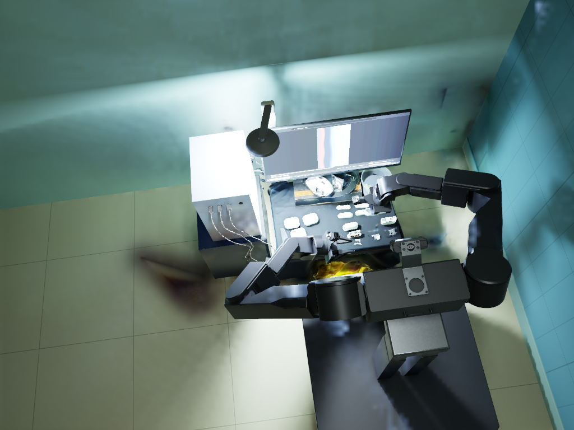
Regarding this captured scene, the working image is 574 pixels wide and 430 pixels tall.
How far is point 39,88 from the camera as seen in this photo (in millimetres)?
1798

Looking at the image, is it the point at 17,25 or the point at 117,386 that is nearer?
the point at 17,25

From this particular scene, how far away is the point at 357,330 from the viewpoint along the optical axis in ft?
6.270

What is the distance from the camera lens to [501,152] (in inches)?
81.90

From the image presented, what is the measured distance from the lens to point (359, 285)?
1384mm

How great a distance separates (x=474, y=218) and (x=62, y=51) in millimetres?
1385

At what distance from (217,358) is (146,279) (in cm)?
48.4

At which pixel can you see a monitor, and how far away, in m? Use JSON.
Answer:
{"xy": [339, 159], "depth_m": 1.934}

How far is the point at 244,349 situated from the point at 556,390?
1.185 m

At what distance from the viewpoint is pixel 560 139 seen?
1.642m

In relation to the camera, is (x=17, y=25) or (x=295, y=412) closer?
(x=17, y=25)

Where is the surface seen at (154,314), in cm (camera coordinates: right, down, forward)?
(-56.4, 42.7, 222.7)

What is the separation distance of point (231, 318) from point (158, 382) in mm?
381

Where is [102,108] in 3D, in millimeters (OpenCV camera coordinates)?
(-683, -394, 1935)

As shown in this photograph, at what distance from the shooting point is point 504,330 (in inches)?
83.36

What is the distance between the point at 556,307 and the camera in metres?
1.809

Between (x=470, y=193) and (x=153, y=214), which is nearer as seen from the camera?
(x=470, y=193)

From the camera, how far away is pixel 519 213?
2000 millimetres
